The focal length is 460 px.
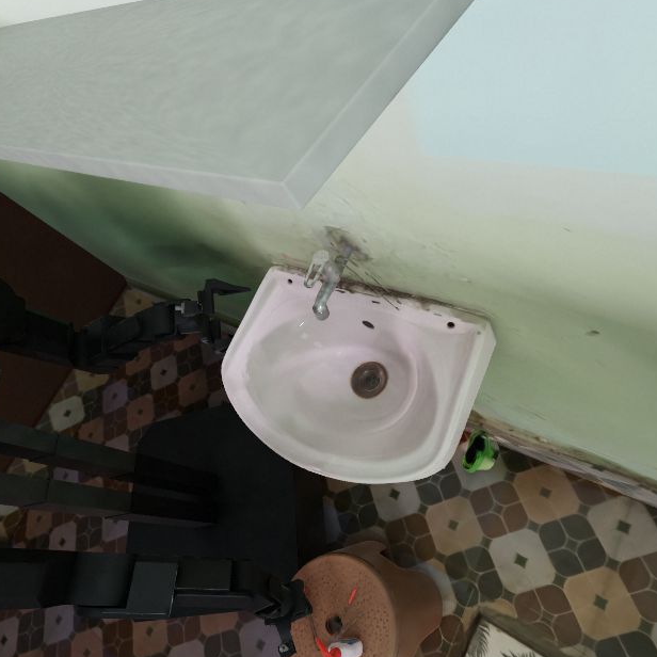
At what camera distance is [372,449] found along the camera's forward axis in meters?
0.700

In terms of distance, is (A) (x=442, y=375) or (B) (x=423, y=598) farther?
(B) (x=423, y=598)

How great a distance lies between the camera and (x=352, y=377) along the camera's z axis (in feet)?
2.935

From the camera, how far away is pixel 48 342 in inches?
36.43

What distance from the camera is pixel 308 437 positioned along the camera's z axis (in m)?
0.759

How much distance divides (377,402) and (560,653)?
0.875 meters

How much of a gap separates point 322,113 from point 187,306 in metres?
0.666

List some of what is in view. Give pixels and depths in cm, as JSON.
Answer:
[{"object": "white soap bottle", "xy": [351, 645], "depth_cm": 96.4}, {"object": "white sink", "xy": [362, 421], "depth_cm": 82.1}, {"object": "metal faucet handle", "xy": [324, 260], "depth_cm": 60.7}]

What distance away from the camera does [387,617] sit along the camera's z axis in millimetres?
1019

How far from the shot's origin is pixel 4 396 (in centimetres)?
183.6

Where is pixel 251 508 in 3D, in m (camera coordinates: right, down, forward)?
(-0.228, 0.532, 1.364)

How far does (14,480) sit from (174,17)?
0.875 metres

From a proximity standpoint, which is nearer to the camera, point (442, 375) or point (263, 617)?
point (442, 375)

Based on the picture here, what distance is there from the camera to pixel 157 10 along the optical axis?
0.385 m

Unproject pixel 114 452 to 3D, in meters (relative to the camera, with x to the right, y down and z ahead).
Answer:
(-0.512, 0.298, 1.106)

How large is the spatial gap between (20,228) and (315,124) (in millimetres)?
1887

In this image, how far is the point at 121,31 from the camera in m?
0.398

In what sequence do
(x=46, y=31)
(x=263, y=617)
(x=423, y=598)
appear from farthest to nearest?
(x=423, y=598) > (x=263, y=617) > (x=46, y=31)
